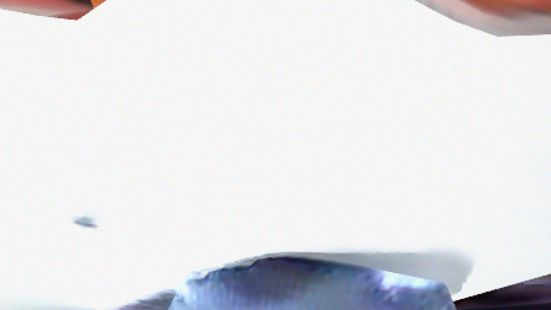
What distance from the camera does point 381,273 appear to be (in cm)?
30.6

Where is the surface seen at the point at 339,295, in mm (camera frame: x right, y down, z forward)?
(30, 67, 307)

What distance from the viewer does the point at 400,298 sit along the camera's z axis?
11.67 inches

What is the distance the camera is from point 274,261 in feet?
1.04

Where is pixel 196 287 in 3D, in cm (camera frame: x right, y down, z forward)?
(-4.1, 7.0, 34.5)

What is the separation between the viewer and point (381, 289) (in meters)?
0.30

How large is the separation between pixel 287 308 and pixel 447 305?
7.7cm

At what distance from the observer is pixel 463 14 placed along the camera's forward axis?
119 millimetres

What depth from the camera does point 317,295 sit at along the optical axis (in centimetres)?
31.2

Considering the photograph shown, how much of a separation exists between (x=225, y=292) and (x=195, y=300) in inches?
0.90

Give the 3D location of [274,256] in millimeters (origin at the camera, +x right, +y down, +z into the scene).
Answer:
(-1, 50, 322)

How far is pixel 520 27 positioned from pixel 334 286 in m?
0.21

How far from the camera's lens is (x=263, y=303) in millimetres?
326

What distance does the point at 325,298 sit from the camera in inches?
12.20

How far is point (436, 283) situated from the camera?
11.75 inches
